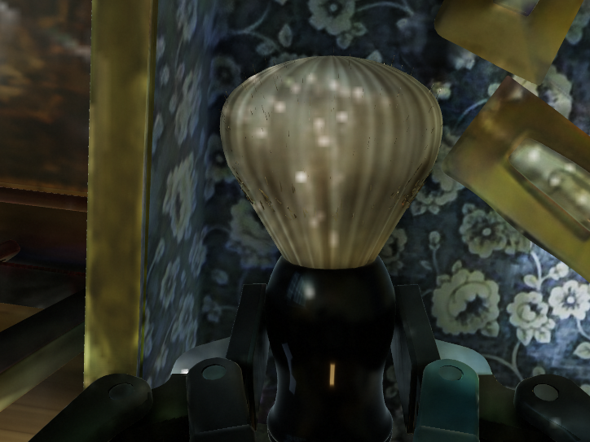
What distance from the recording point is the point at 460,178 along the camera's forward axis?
0.181 metres

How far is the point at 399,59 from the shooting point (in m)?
0.179

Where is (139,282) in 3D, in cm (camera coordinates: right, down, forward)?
(-3.6, 1.4, 14.5)

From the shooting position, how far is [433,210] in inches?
7.28

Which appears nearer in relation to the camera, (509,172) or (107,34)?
(107,34)

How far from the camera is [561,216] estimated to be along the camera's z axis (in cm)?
17.9

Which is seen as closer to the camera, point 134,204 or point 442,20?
point 134,204

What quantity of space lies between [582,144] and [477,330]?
63 millimetres

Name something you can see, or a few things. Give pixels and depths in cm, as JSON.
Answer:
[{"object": "shaving brush", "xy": [340, 166], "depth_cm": 13.4}]

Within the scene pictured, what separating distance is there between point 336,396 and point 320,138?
0.068m

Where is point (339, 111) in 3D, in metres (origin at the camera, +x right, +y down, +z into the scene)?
(0.009, -0.023, 0.131)

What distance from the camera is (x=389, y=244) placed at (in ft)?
0.619

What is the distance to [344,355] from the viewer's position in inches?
6.06

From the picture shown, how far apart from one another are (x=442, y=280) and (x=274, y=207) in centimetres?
6.8

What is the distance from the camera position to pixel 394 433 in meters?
0.199

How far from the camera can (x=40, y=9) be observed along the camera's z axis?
0.226 m

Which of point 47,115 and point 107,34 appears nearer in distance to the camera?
point 107,34

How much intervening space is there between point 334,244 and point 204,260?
0.194 ft
